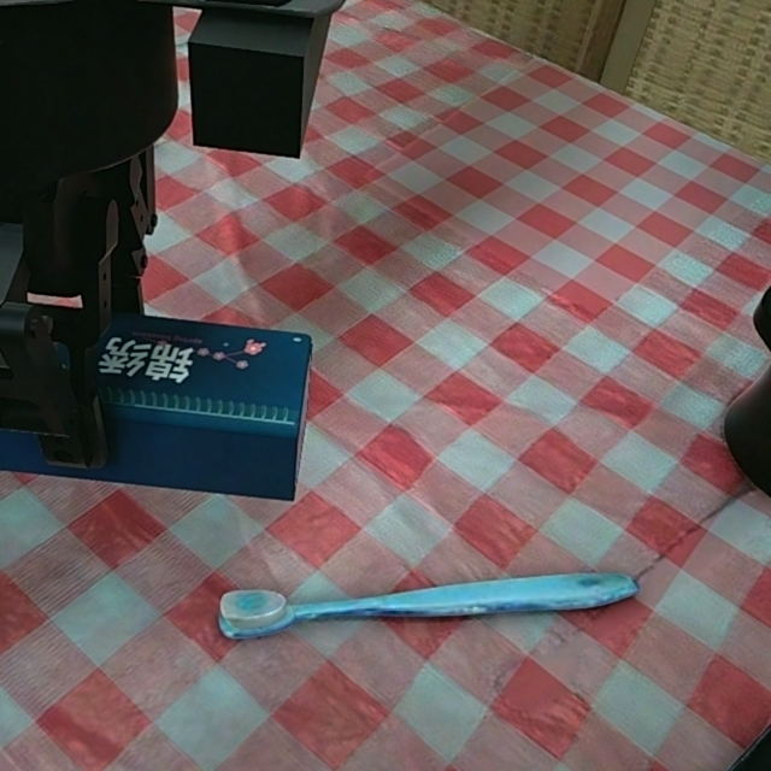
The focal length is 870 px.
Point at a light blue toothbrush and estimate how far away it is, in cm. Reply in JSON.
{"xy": [575, 593], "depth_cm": 37.8}
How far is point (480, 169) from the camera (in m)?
0.632
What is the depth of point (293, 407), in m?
0.311
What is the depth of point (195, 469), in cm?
32.3
